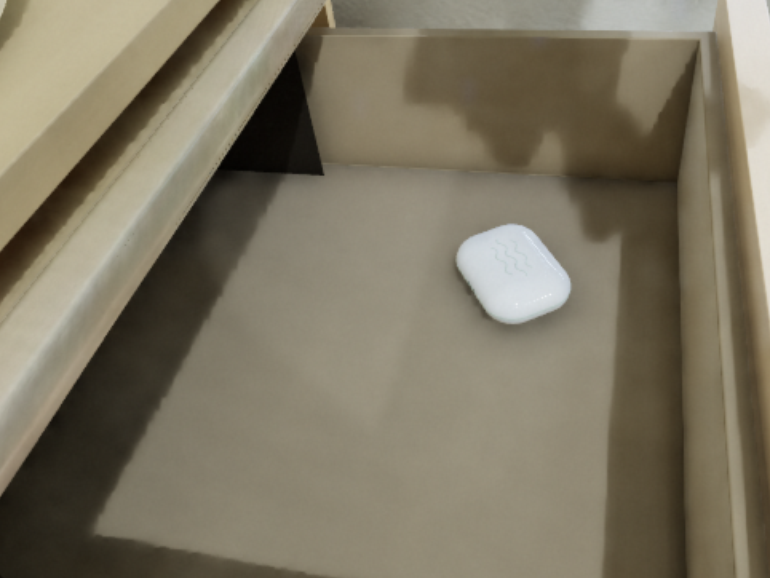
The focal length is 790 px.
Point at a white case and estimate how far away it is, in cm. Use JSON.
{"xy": [502, 256], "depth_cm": 39.6}
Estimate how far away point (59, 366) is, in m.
0.226
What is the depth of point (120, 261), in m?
0.250
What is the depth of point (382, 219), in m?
0.460
